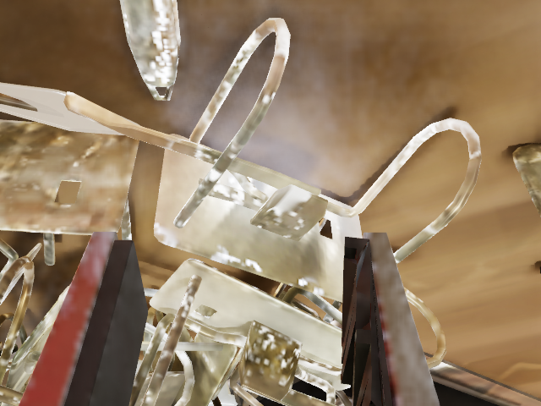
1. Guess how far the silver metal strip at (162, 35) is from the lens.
That's 19.1 cm.
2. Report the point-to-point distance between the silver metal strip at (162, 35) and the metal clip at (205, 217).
Best guess: 6.5 cm.
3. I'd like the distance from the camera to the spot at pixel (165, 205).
20.3 cm or so.
